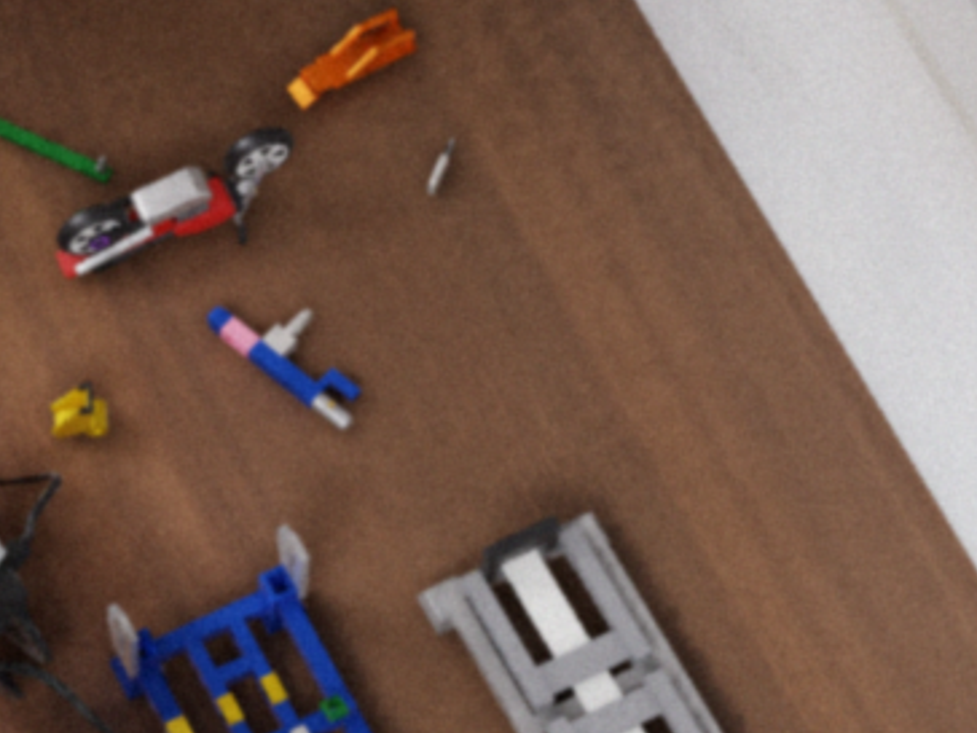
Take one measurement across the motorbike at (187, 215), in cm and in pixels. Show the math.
Physical span ≈ 13.8 cm
Edges: (64, 272), (260, 182)
Span in pixels = √((260 - 64)² + (272 - 182)²) = 216 px
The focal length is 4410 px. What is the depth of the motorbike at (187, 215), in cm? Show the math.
Distance = focal length × physical span / span in pixels = 4410 × 13.8 / 216 = 281.8 cm
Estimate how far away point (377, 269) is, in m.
2.831
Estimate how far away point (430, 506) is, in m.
2.754
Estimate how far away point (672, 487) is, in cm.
276.5
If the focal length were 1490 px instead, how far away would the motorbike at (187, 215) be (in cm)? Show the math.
Distance = focal length × physical span / span in pixels = 1490 × 13.8 / 216 = 95.2 cm
